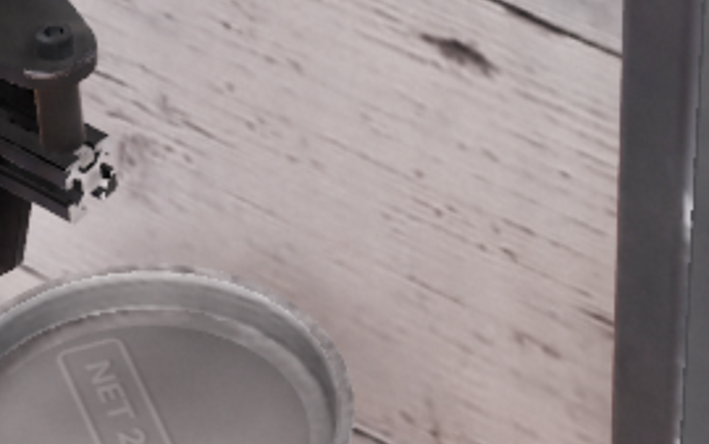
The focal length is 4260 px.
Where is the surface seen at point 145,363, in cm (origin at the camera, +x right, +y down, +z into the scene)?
(-3.3, 2.2, 67.0)

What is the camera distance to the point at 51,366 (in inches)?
26.38

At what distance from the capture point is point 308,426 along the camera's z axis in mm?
659

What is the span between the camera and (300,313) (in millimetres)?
667

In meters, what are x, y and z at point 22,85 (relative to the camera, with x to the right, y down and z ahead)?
(-0.045, -0.019, 0.583)

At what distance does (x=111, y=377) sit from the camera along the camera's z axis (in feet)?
2.192

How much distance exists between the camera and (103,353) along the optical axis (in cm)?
67.2

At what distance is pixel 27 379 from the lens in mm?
668

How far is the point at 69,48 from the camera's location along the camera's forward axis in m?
0.581

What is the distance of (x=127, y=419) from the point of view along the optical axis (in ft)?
2.169

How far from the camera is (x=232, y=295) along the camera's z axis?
674 mm
